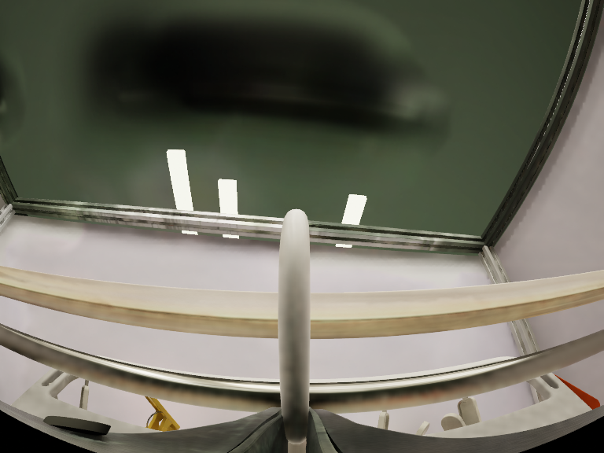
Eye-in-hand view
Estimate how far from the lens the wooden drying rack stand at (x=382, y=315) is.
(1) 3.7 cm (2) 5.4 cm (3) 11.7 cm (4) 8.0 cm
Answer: (3) 11.7 cm
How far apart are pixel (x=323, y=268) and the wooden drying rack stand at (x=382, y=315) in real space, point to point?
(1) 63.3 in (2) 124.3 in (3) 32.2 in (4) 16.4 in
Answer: (4) 16.4 in
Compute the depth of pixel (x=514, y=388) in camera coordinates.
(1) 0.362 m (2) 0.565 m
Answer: (1) 0.362 m
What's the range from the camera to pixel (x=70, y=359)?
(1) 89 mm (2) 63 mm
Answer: (1) 89 mm
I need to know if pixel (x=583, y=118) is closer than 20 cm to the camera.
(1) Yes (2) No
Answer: (2) No
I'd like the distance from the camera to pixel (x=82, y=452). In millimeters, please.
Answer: 18 mm.
